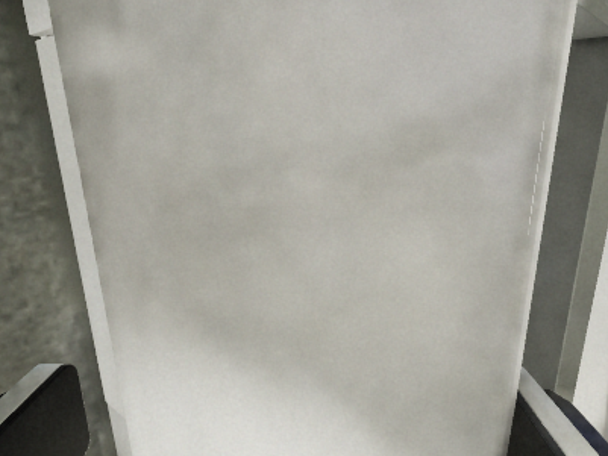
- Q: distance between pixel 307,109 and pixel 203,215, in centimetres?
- Roughly 4.6 centimetres in a straight line.
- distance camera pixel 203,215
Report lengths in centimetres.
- Maybe 11.7 centimetres.
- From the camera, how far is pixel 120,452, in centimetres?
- 80.2 centimetres or so.
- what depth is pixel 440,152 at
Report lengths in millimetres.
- 69 millimetres or so.
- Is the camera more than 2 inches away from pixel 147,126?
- Yes.
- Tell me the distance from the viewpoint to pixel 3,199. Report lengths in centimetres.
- 73.4 centimetres or so.
